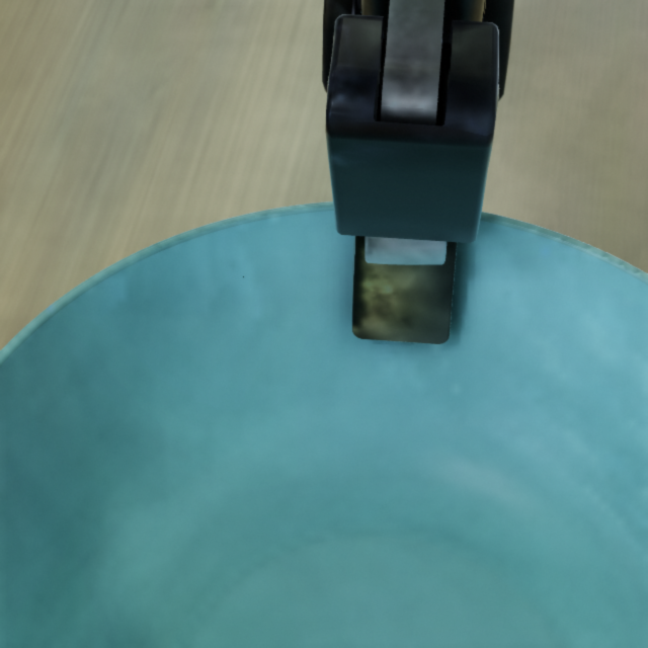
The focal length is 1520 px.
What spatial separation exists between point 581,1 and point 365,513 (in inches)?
9.24

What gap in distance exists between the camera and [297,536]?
349 mm

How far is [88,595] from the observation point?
0.326 metres

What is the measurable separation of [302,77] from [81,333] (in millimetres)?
192

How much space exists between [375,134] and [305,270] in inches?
3.72

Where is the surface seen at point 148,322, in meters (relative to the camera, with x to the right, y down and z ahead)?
(-0.038, 0.000, 0.328)

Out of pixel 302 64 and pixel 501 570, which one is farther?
pixel 302 64

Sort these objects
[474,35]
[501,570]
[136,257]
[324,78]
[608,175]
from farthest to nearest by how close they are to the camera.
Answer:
[608,175] → [501,570] → [136,257] → [324,78] → [474,35]

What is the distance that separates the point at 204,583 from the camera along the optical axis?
0.340 metres

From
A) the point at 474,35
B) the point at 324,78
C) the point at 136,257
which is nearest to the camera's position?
the point at 474,35

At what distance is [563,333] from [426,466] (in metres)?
0.047

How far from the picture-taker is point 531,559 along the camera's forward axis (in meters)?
0.343

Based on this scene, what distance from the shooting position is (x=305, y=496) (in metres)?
0.352

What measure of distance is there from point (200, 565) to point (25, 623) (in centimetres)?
4.7

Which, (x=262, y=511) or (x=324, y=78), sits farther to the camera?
(x=262, y=511)

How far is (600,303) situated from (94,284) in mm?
107

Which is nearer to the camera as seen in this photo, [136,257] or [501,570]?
[136,257]

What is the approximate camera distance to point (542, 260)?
1.068ft

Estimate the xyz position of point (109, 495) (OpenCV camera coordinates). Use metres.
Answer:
(-0.047, 0.038, 0.334)

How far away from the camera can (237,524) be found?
0.348 metres

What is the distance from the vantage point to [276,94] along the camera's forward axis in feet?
1.574

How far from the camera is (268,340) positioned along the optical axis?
344mm

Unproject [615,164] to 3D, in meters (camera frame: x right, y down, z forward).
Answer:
(0.089, -0.049, 0.464)
